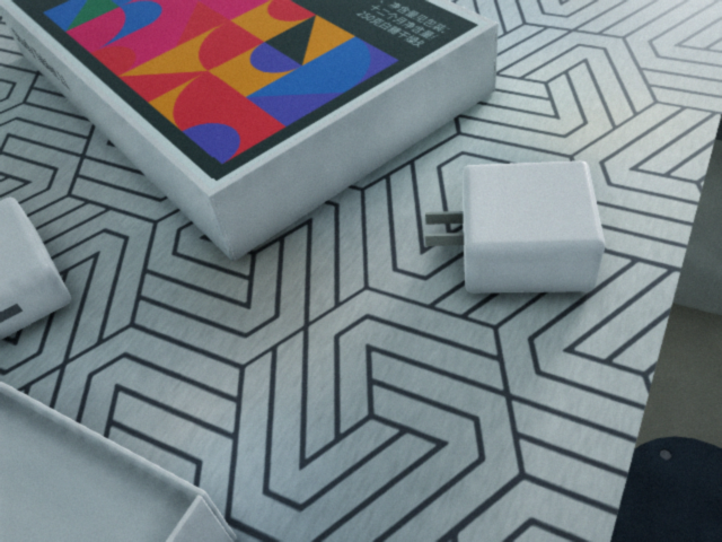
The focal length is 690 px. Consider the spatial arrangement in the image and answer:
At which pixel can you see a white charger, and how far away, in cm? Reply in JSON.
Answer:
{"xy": [517, 229], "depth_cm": 26.6}

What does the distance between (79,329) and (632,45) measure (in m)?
0.324

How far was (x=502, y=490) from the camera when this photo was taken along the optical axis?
23.1cm

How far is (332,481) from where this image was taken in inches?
9.46

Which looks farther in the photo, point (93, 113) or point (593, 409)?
point (93, 113)

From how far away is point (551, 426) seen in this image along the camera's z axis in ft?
0.802

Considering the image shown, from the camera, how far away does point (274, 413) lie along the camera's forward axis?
10.24 inches

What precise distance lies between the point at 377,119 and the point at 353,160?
0.073 feet

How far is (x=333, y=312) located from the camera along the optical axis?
288 millimetres

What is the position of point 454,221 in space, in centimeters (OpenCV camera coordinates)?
(4.0, -2.1, 29.6)

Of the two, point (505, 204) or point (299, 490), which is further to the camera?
point (505, 204)

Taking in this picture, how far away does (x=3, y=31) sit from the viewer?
0.480 metres

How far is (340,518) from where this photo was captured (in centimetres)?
23.1

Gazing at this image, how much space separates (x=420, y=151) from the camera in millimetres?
348

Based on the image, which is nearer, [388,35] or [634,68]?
[388,35]

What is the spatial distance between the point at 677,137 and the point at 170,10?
0.276 metres

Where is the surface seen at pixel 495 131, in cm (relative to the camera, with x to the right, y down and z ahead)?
(6.8, -7.1, 35.2)

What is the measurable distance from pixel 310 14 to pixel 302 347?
189mm
